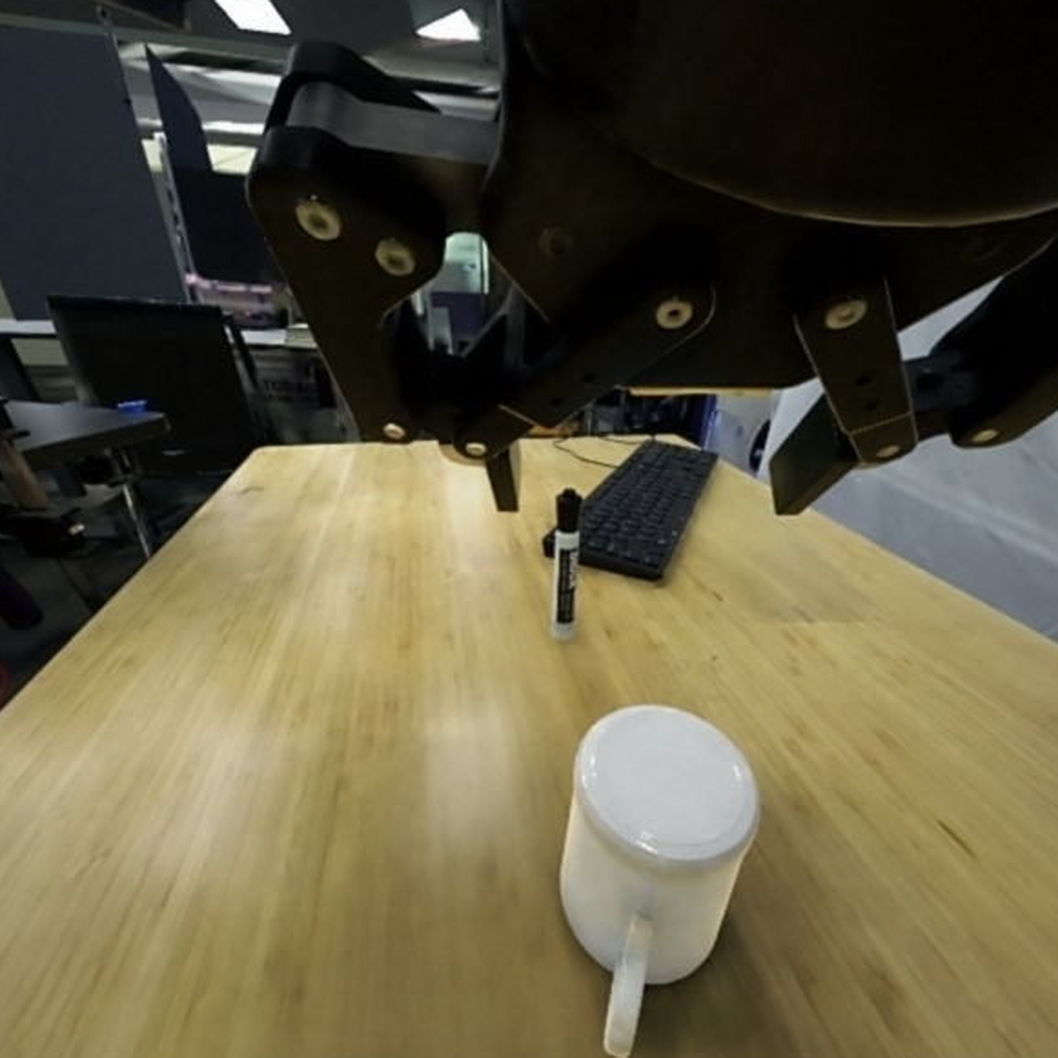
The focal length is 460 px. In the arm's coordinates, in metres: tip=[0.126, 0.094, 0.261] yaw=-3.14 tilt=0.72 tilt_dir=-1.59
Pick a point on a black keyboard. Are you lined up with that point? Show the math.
Black keyboard: pixel (656, 518)
Spot straight below the gripper: (601, 785)
Offset right in the picture: about 0.086 m
Offset up in the picture: about 0.325 m
Picture right, in the arm's axes = (cos(yaw), sin(yaw)) = (cos(-3.14), sin(-3.14)) = (-1.000, -0.002)
Picture up, in the arm's axes = (-sin(yaw), cos(yaw)) = (0.002, -1.000)
Move = offset right * picture right + offset up * picture up = 0.086 * (-1.000, -0.002) + 0.325 * (0.002, -1.000) = (-0.085, -0.325) m
New position = tip + move = (0.126, 0.094) + (-0.085, -0.325) = (0.041, -0.231) m
Length of the move = sqrt((-0.085)^2 + (-0.325)^2) = 0.336 m
Lined up (within 0.02 m)? 0.336 >= 0.02, so no
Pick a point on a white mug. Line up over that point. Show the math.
White mug: pixel (676, 833)
Spot straight below the gripper: (601, 785)
Offset right in the picture: about 0.012 m
Offset up in the picture: about -0.074 m
Picture right, in the arm's axes = (cos(yaw), sin(yaw)) = (cos(-3.14), sin(-3.14)) = (-1.000, -0.002)
Picture up, in the arm's axes = (-sin(yaw), cos(yaw)) = (0.002, -1.000)
Move = offset right * picture right + offset up * picture up = 0.012 * (-1.000, -0.002) + (-0.074) * (0.002, -1.000) = (-0.012, 0.074) m
New position = tip + move = (0.126, 0.094) + (-0.012, 0.074) = (0.114, 0.168) m
Length of the move = sqrt((-0.012)^2 + 0.074^2) = 0.075 m
Lined up before moving (within 0.02 m)? 0.075 >= 0.02, so no
